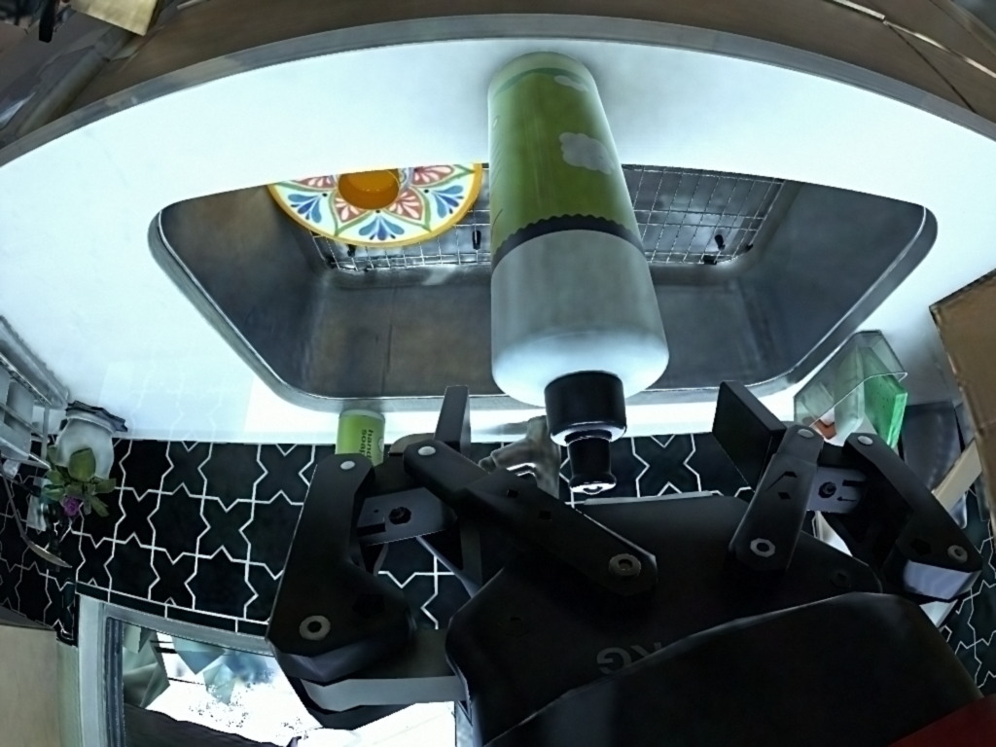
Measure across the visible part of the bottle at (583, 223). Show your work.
Real span: about 5.6 cm
Opposite edges: (490, 234), (636, 218)
Apparent span = sqrt((636 - 490)^2 + (234 - 218)^2) = 147 px
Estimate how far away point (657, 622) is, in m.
0.068
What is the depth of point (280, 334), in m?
0.605
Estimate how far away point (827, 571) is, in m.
0.072
